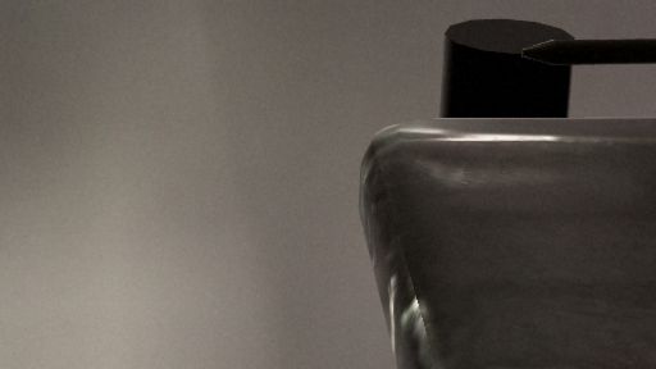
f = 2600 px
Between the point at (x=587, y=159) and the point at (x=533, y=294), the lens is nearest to the point at (x=533, y=294).
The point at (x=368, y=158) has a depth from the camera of 71.8 cm.
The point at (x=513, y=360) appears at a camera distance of 56.7 cm.
